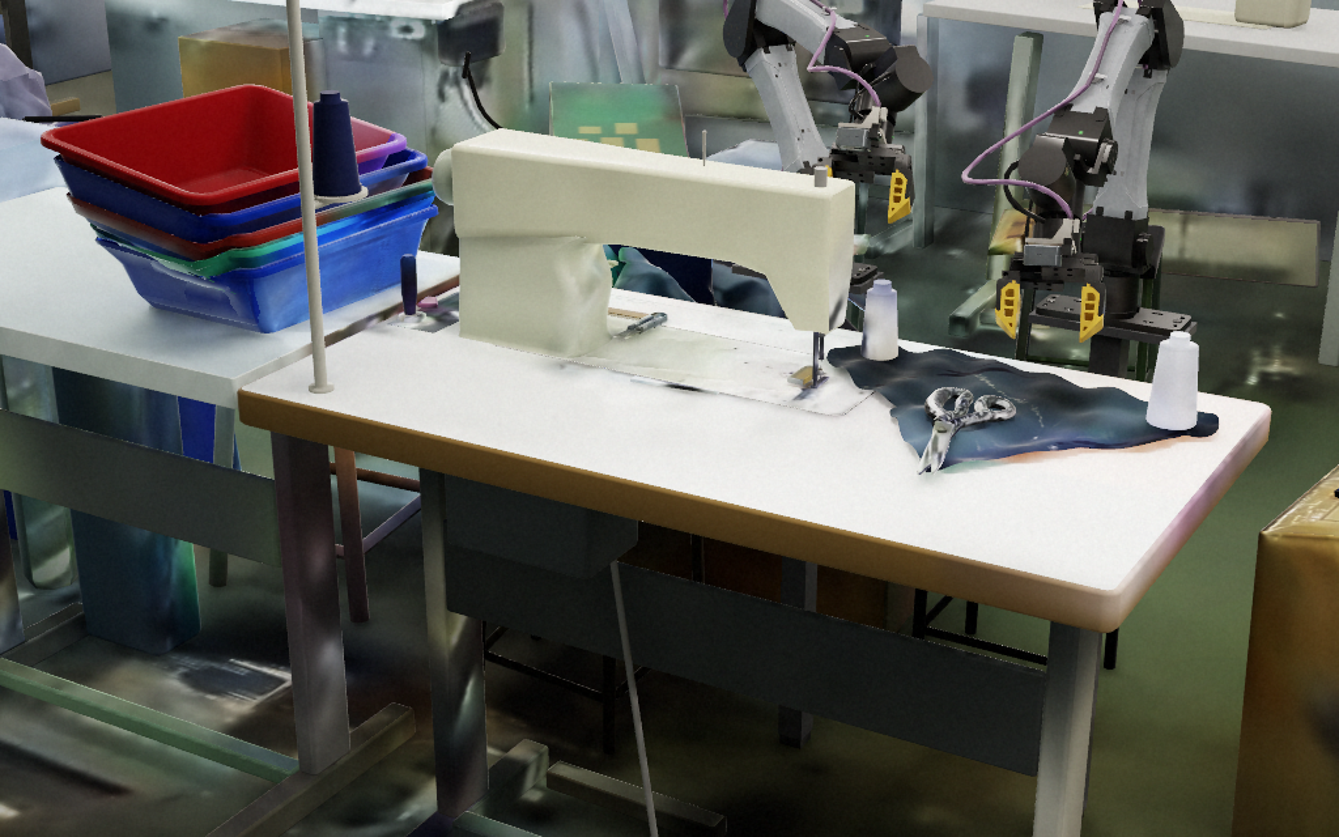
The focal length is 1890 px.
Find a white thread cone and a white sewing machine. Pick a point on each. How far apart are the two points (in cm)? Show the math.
White thread cone: at (1182, 357), depth ≈ 218.6 cm
White sewing machine: at (531, 259), depth ≈ 246.7 cm
Gap across the image ≈ 78.5 cm
Depth gap = 246.7 − 218.6 = 28.1 cm
Distance = √(gap across the image² + depth gap²) = √(78.5² + 28.1²) = 83.4 cm
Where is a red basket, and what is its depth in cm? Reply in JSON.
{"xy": [272, 233], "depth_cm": 244.9}
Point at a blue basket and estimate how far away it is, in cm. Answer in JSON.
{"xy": [217, 230], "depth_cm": 241.6}
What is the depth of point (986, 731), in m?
2.266
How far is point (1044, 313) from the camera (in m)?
2.582
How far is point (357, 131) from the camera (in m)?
2.697
